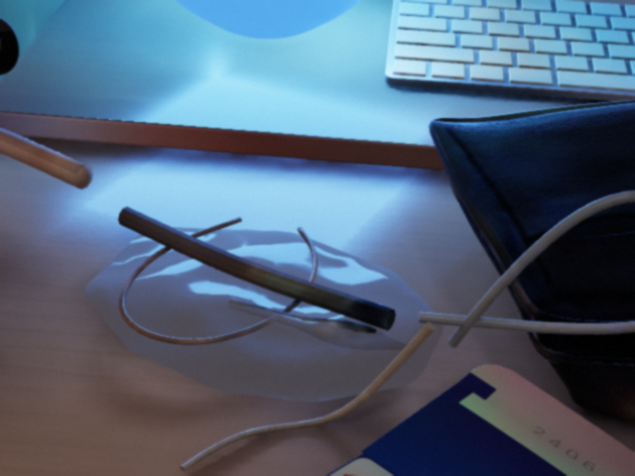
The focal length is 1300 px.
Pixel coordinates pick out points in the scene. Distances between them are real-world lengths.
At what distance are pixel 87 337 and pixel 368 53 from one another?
0.274 metres

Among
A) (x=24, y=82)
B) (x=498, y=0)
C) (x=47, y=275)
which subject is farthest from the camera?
(x=498, y=0)

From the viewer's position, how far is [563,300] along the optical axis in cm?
42.2

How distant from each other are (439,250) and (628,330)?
0.136 metres

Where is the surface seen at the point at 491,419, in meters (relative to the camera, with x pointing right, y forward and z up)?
(0.048, 0.361, -0.050)

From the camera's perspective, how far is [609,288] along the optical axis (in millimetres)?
425

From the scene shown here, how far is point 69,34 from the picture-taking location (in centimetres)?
67.8

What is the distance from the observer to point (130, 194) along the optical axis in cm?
55.3

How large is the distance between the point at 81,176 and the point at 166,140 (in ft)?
0.249

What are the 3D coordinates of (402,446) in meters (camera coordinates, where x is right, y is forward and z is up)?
(0.023, 0.356, -0.057)

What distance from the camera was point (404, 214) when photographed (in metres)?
0.548

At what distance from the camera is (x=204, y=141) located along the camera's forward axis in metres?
0.589

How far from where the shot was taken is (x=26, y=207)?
53.9 centimetres

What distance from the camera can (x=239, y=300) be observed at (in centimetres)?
46.5

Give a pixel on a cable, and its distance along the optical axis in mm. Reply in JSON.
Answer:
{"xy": [573, 221], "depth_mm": 374}

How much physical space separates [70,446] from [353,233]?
169 millimetres

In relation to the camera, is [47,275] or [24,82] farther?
[24,82]

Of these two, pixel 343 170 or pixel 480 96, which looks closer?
pixel 343 170
